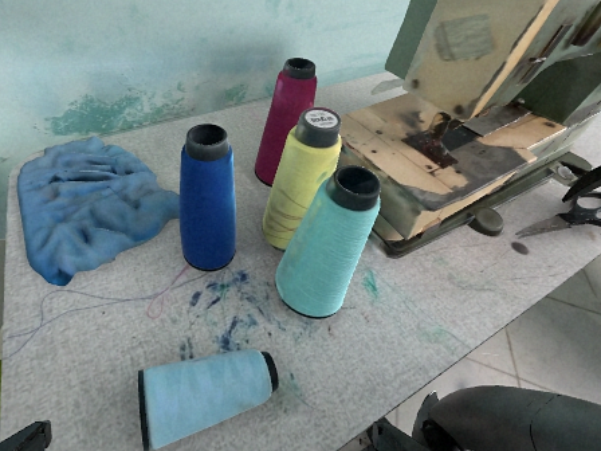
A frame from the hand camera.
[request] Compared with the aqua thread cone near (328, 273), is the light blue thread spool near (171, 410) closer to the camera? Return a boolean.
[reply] True
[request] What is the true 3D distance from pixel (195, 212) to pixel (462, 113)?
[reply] 26.9 centimetres.
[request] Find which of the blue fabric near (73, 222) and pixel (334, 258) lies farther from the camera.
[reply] The blue fabric near (73, 222).
